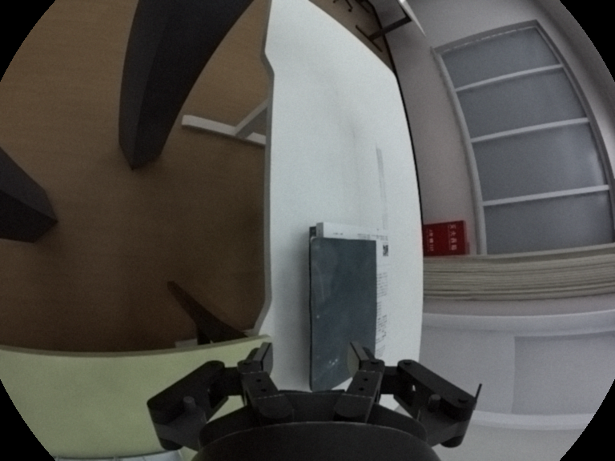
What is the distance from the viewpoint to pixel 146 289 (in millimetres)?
729

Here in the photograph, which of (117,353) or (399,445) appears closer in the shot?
(399,445)

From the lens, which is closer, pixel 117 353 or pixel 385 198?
pixel 117 353

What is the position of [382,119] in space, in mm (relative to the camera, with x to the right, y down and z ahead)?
(210, -311, 587)

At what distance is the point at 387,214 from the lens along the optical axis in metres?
0.53

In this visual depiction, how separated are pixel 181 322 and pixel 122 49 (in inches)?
50.75

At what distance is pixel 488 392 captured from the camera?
0.58 metres

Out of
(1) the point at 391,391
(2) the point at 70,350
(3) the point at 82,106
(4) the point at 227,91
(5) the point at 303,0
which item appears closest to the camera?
(1) the point at 391,391

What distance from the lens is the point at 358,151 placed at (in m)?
0.48

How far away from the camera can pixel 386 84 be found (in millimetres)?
664

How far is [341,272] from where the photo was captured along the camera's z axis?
30.6 centimetres

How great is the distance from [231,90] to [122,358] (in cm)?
125.4

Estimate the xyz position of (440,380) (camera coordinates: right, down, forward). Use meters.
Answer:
(0.064, 0.072, 0.085)

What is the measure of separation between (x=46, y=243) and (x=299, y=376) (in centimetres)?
94.1

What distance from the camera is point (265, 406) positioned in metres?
0.07

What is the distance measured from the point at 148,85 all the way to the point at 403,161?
68.9 cm

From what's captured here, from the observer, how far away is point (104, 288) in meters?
0.61
